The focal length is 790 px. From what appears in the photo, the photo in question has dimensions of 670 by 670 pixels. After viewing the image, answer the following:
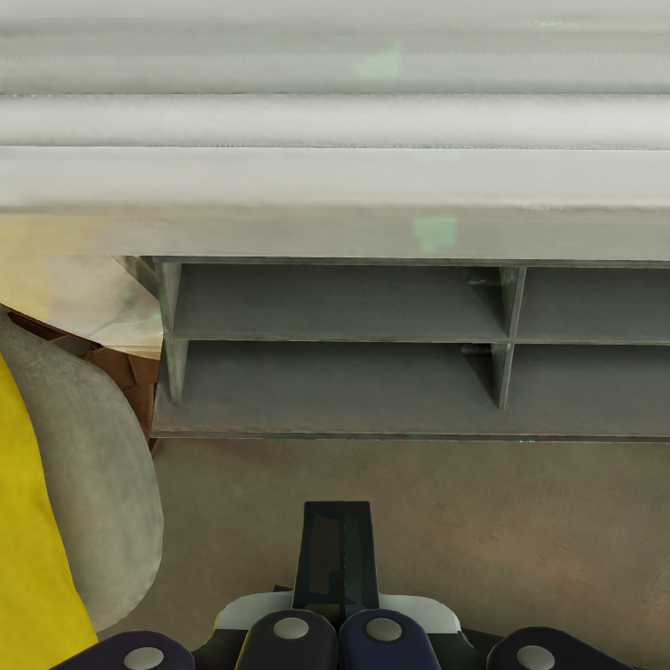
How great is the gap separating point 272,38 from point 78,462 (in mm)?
383

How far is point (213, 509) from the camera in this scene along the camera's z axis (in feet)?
3.105

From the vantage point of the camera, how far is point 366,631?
0.102 meters

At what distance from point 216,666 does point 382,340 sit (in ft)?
0.300

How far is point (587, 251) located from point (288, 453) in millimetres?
825

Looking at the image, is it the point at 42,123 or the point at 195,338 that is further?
the point at 195,338

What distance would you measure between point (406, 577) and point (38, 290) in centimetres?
84.2

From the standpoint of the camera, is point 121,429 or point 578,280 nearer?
point 578,280

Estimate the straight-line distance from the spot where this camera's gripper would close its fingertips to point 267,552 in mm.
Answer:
833

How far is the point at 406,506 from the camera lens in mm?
945

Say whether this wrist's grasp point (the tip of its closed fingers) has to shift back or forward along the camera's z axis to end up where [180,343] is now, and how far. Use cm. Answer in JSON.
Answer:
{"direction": "forward", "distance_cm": 4.0}

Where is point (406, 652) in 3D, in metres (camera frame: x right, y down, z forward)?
(0.009, 0.040, 0.098)

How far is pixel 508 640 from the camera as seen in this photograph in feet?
0.330

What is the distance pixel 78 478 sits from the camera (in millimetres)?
445

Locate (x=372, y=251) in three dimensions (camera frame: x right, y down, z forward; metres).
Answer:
(0.007, -0.015, 0.142)

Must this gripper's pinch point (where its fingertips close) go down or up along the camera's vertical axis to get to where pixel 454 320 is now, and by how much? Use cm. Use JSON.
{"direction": "up", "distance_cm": 4.3}

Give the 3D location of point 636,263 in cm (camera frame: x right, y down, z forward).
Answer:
(6.4, -1.5, 16.8)

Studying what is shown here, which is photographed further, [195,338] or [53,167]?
[195,338]

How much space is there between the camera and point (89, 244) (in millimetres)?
139

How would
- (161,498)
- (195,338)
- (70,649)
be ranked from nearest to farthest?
(195,338) < (70,649) < (161,498)

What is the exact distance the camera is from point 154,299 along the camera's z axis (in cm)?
20.3

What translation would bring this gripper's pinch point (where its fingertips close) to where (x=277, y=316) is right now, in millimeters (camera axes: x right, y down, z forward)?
(-14, -45, 33)

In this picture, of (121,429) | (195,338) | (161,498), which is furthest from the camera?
(161,498)

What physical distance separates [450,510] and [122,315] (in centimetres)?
79.3

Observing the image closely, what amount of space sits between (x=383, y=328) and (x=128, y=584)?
323mm

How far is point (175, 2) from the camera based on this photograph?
10.4cm

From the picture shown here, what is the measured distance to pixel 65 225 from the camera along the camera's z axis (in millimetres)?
128
